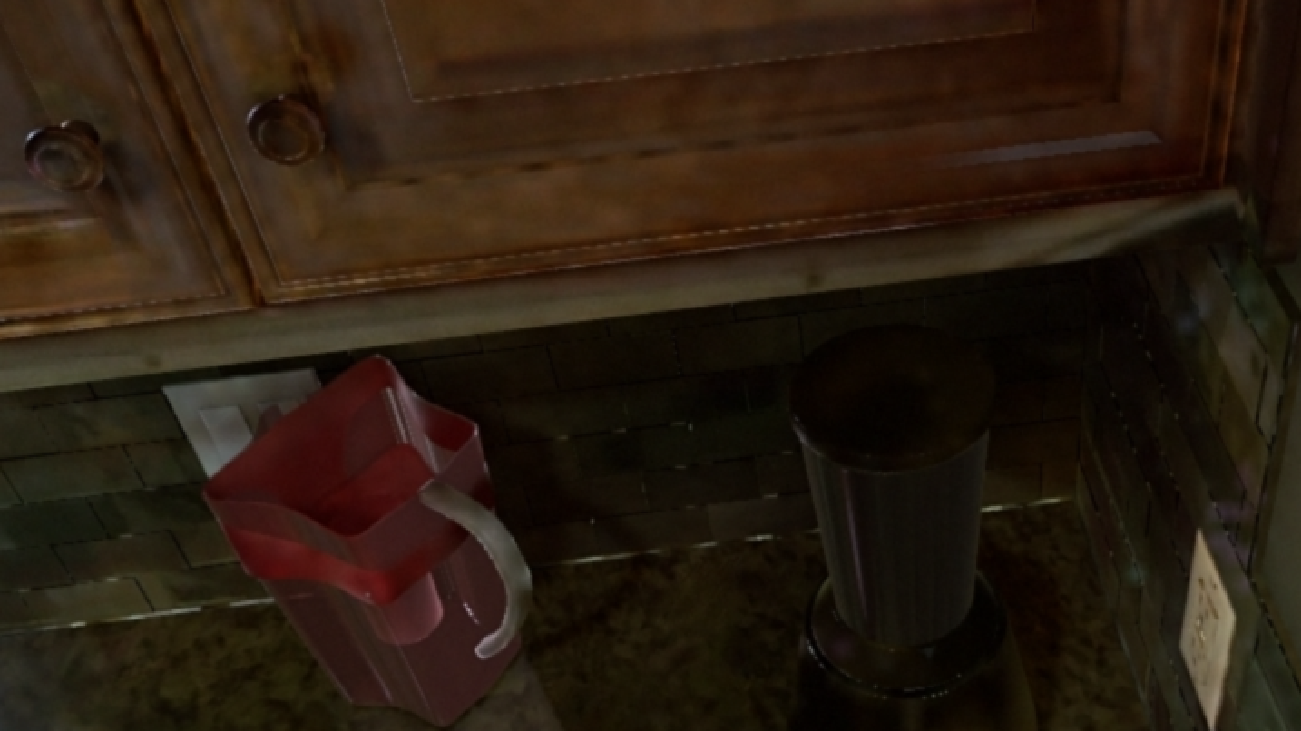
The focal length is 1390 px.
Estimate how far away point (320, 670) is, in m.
1.170
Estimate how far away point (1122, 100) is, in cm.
64.8
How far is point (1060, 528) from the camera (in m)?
1.232
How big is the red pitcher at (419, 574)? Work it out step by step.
Physical size ≈ 27.5 cm
Edges: (285, 401), (499, 676)
Apparent size = √((499 − 285)² + (676 − 401)²) = 348 px
